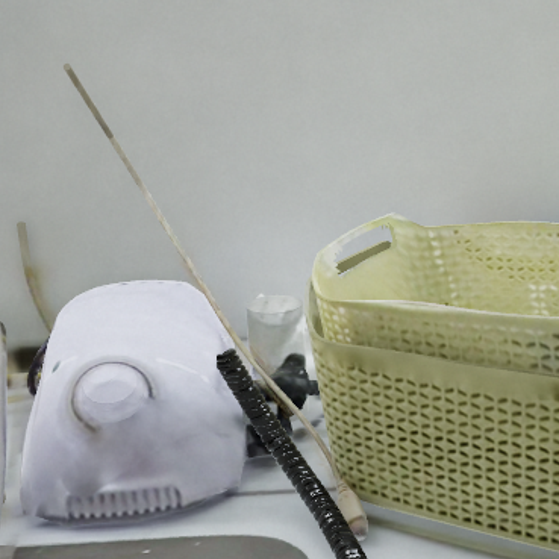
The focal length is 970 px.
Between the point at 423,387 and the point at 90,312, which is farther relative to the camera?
the point at 90,312

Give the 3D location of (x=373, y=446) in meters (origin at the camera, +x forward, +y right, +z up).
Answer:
(0.408, 0.040, -0.070)

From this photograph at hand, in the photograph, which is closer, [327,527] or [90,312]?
[327,527]

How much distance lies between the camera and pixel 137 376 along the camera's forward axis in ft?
1.392

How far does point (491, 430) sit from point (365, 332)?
65 mm

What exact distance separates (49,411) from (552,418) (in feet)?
0.688

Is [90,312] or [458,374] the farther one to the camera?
[90,312]

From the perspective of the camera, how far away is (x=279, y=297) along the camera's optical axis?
0.519 m

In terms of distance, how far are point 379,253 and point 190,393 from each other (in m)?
0.110

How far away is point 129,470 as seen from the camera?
0.420m

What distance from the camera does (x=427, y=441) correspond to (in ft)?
1.288

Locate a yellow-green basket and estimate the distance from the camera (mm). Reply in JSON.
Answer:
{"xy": [485, 461], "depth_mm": 380}

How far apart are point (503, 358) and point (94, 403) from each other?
0.556 ft

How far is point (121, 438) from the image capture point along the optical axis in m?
0.418

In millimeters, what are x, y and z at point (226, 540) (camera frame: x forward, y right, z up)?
(410, -21, -108)

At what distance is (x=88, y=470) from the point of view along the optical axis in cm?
41.8

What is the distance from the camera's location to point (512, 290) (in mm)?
471

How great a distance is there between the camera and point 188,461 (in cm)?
42.8
